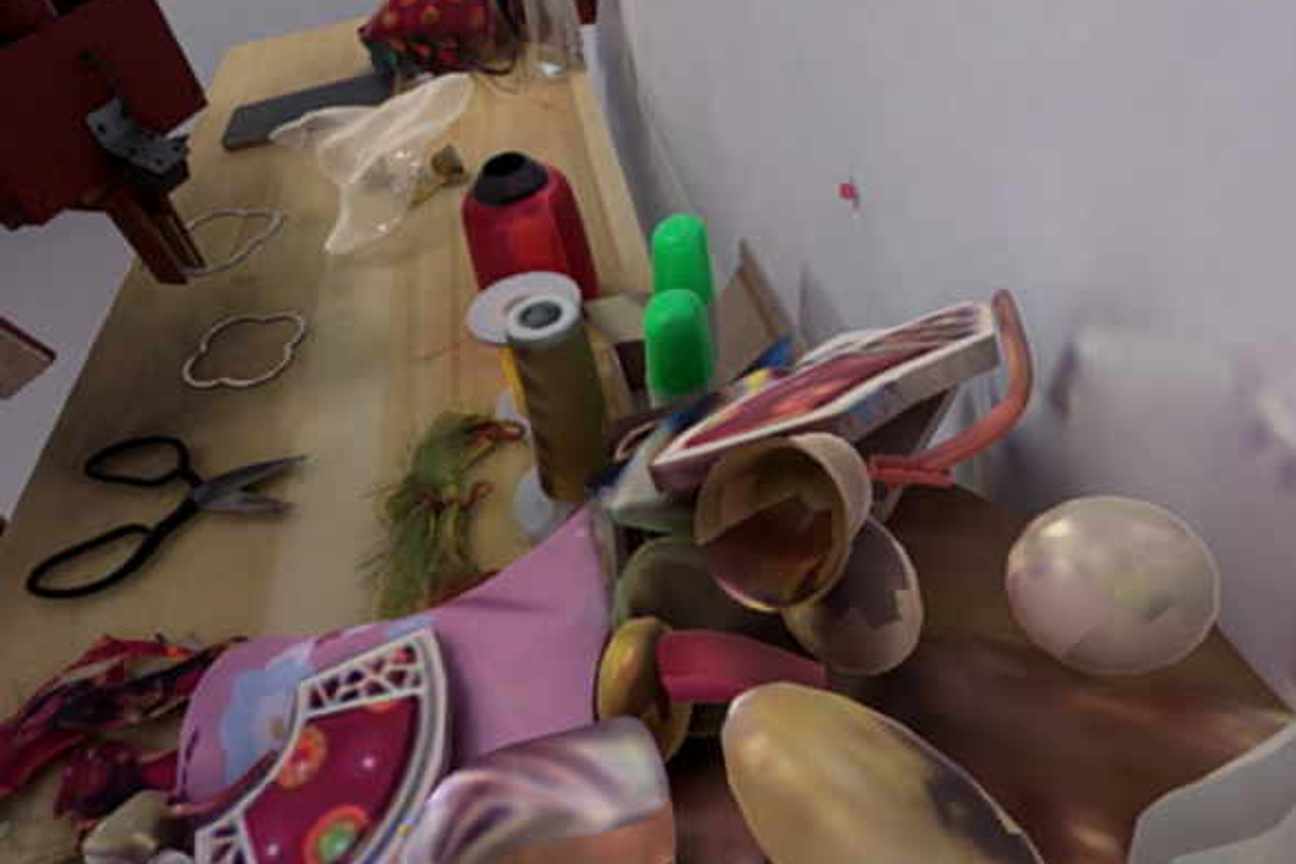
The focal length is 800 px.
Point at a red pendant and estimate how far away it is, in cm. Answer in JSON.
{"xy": [903, 381], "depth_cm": 16.0}
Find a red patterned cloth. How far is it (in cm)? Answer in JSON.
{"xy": [432, 18], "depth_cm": 76.6}
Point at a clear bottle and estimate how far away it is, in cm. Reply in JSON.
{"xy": [540, 9], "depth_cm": 71.7}
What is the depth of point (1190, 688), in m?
0.158
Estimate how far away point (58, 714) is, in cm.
33.6
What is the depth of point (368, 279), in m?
0.570
